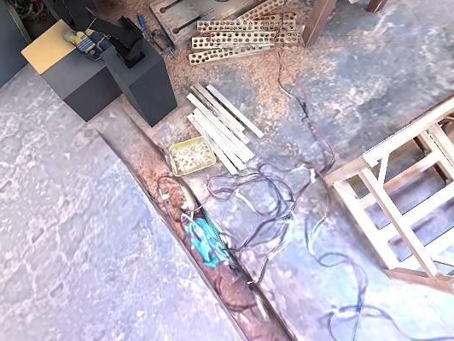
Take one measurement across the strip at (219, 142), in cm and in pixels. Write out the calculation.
Physical span ≈ 30.0 cm
Edge pixels: (194, 114), (244, 170)
Span in the image = √((244 - 194)² + (170 - 114)²) = 75 px
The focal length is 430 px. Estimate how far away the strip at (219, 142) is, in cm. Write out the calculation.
Distance from the camera = focal length × physical span / span in the image = 430 × 30.0 / 75 = 172.0 cm
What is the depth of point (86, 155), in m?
1.731
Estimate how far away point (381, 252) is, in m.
1.573
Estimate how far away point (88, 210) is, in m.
1.678
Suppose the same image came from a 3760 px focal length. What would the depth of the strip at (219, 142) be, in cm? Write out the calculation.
Distance from the camera = focal length × physical span / span in the image = 3760 × 30.0 / 75 = 1504.0 cm
